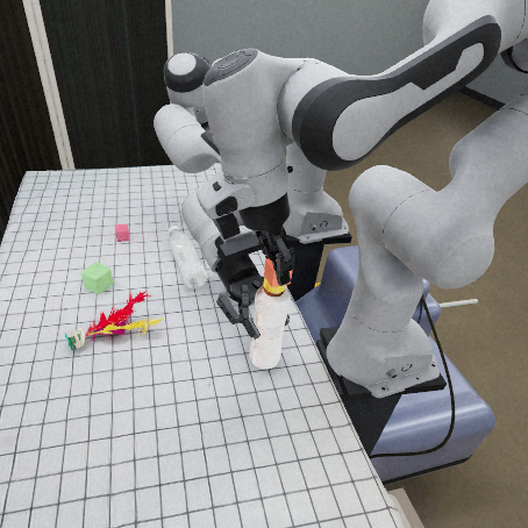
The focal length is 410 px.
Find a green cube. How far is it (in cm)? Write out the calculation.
Position in the image: (99, 278)
Edges: (85, 287), (109, 268)
Span in the image = sqrt((109 - 85)**2 + (287 - 268)**2) = 31 px
True span ~ 7.7 cm
Depth = focal length * true span / span in the image = 410 * 7.7 / 31 = 101.8 cm
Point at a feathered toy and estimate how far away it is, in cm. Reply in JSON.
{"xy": [121, 315], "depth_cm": 88.4}
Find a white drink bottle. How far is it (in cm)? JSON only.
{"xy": [269, 351], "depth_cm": 79.8}
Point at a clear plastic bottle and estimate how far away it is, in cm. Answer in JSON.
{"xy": [186, 256], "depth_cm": 101.4}
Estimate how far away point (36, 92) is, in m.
1.59
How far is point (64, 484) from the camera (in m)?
0.65
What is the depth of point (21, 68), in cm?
149.8
